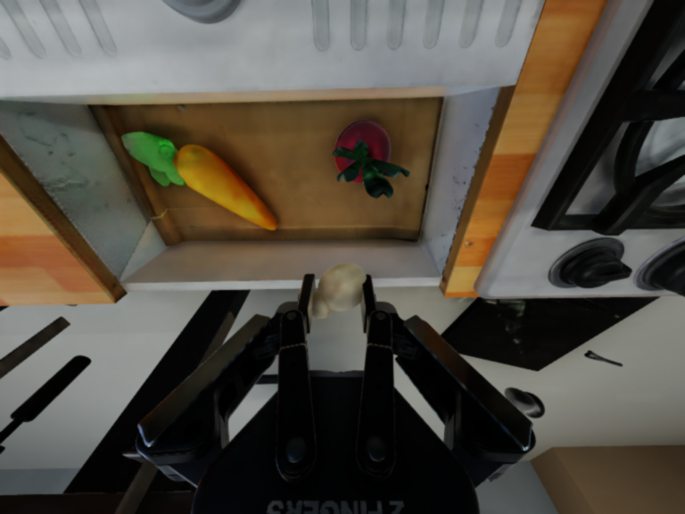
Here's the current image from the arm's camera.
### What's the range from the camera to the stove knob @ 593,270? Round it.
15 centimetres.

### What's the camera depth reading for the red radish @ 350,153? Round it.
13 centimetres.

### please estimate depth for the yellow toy vegetable @ 203,172
Round it.
20 centimetres.

### Depth reading at the spot at 499,406? Round it.
8 centimetres.

